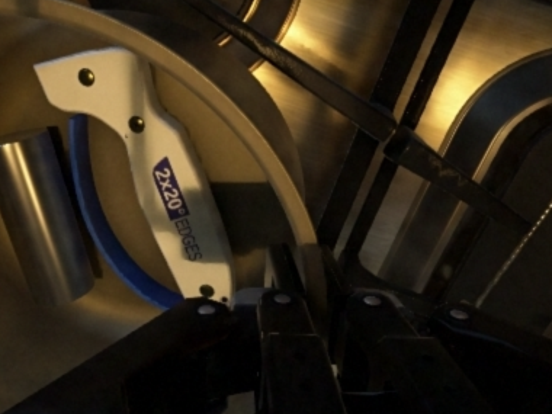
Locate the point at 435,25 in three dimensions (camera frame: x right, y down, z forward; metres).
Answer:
(0.084, -0.098, 0.304)

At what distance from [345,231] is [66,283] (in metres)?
0.184

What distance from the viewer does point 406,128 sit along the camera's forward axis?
0.263 meters

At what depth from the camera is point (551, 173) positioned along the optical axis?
0.296m

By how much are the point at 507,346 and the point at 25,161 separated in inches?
7.31

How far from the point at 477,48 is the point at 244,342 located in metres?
0.253

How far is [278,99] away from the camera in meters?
0.317

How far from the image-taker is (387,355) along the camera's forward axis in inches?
3.96

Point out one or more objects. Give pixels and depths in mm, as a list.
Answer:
- knife sharpener (191, 217): 228 mm
- metal cylinder (21, 192): 209 mm

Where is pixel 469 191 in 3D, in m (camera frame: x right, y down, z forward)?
(0.088, -0.006, 0.255)

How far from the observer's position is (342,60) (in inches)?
12.19

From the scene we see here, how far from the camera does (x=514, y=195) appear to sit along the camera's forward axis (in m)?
0.300

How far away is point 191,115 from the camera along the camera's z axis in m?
0.227

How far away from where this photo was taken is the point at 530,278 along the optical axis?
0.316 m

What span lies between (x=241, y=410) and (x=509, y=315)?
206 millimetres
